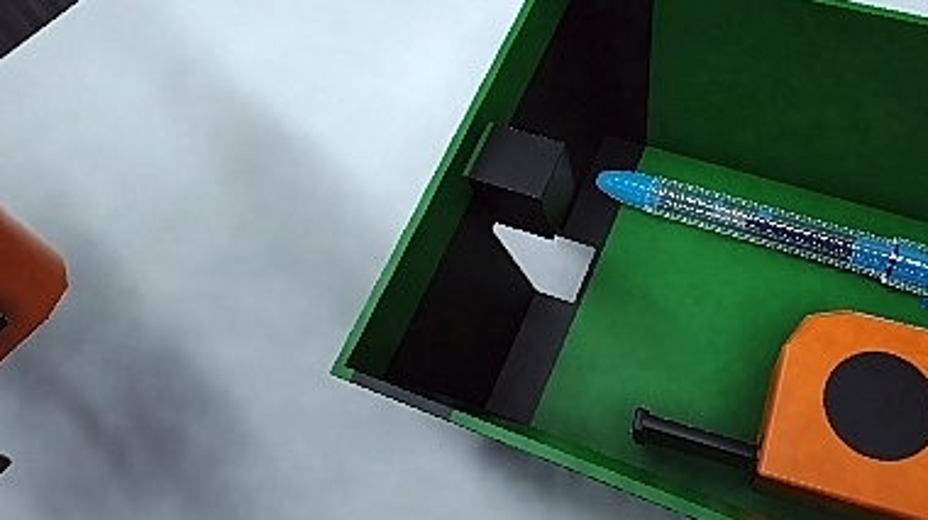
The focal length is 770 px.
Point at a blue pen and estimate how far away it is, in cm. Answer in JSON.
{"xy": [721, 208], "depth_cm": 22.3}
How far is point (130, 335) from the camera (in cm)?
24.4
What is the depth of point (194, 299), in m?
0.247
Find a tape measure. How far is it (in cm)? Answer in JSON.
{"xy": [855, 413], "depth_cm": 18.0}
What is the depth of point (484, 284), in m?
0.202
